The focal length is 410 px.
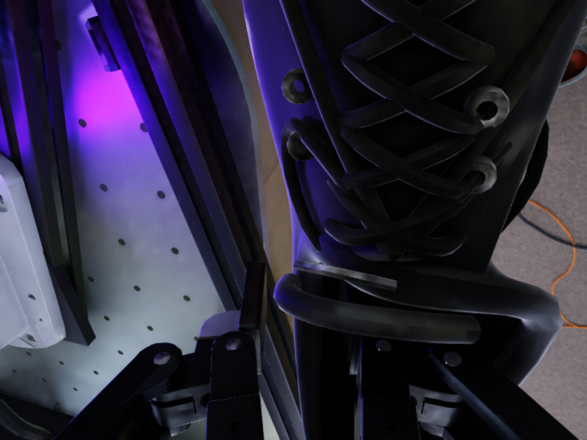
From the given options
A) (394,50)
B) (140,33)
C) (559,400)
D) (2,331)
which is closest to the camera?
(394,50)

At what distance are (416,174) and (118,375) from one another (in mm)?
88

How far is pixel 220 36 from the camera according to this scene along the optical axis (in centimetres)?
17.7

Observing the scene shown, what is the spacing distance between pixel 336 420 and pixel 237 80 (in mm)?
171

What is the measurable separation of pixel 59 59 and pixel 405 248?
0.207 metres

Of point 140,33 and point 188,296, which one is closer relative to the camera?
point 140,33

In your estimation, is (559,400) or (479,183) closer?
(479,183)

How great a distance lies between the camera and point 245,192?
0.710 feet

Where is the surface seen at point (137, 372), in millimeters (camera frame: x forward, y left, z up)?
(105, 41, -40)

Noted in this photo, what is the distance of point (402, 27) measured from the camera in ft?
0.246

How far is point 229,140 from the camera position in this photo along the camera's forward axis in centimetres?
20.3

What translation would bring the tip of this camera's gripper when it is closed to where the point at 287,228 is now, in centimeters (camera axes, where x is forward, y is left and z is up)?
(7.1, 0.8, 1.8)

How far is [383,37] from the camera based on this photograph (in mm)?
77

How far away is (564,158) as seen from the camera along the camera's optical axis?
103.0cm

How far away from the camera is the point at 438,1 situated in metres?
0.073

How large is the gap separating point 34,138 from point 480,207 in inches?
8.53

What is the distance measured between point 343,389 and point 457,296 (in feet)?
0.484

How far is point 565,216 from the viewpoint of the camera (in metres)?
1.107

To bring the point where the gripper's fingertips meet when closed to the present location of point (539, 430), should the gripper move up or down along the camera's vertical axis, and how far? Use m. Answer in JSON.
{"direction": "down", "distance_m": 0.024}

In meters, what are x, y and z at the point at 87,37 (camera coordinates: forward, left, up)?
(0.197, 0.100, 0.088)

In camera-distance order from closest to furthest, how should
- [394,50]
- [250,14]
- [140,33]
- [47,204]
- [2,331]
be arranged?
[394,50] < [250,14] < [140,33] < [47,204] < [2,331]

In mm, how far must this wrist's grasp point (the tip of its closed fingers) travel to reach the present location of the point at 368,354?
52

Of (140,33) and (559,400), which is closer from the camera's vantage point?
(140,33)

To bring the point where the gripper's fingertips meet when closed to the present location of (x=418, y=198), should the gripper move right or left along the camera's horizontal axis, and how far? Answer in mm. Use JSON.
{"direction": "right", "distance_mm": 24}

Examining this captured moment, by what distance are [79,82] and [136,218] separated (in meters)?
0.083

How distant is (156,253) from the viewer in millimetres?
264

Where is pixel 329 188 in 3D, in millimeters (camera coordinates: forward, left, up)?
(104, -9, 8)
